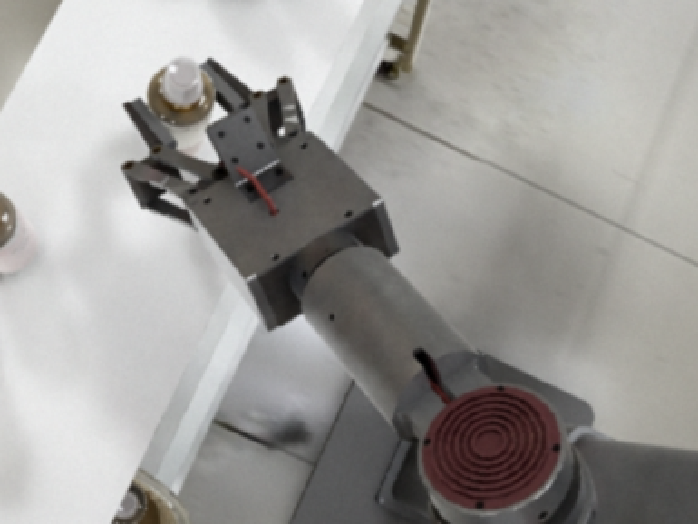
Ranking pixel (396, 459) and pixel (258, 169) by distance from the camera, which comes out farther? pixel (396, 459)
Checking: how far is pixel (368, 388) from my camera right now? 50.3 cm
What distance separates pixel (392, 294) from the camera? 51.5 cm
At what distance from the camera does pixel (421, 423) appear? 48.1 cm
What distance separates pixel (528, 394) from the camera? 47.4 cm
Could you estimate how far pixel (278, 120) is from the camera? 67.9 cm
